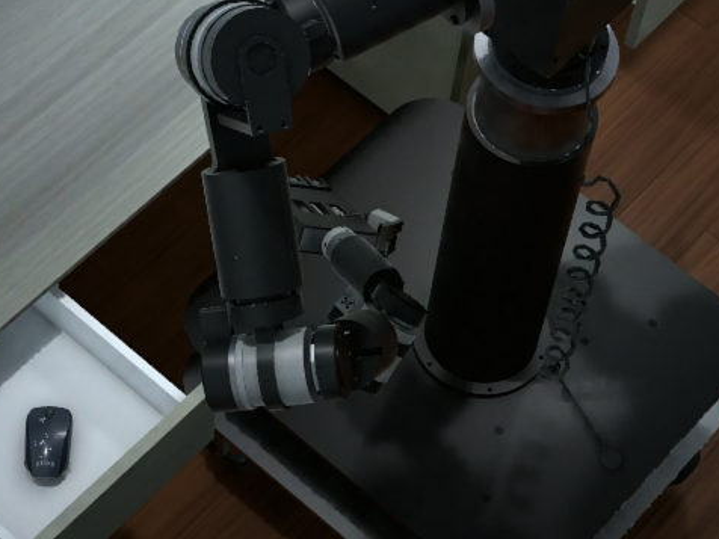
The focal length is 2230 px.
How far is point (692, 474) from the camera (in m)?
3.418
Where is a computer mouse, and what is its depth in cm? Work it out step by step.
Location: (38, 461)
Endpoints: (24, 443), (70, 443)
Apparent size = 70 − 24 = 46 px
Real size ≈ 5.5 cm
Depth = focal length × real size / apparent size = 2230 × 5.5 / 46 = 266.6 cm
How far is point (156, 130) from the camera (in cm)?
281.7
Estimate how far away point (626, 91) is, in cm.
382.8
